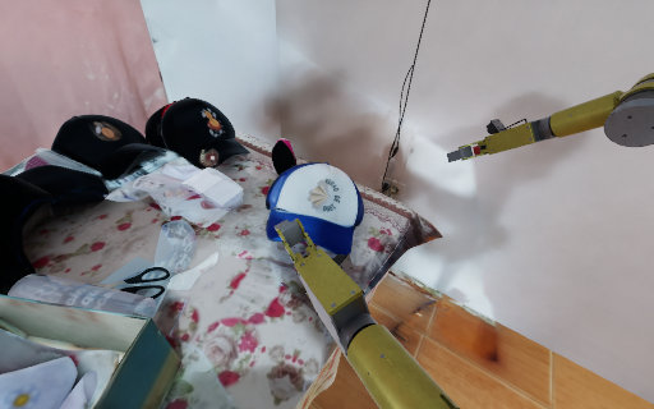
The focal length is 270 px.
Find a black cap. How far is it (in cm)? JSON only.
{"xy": [196, 139], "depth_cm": 75.7}
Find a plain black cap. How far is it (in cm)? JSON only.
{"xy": [70, 192], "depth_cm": 55.3}
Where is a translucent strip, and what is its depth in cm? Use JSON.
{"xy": [179, 281], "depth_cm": 49.1}
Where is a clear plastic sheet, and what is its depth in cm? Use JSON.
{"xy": [175, 235], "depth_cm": 56.7}
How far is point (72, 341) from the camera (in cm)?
39.7
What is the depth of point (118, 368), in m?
0.271
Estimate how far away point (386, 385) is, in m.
0.213
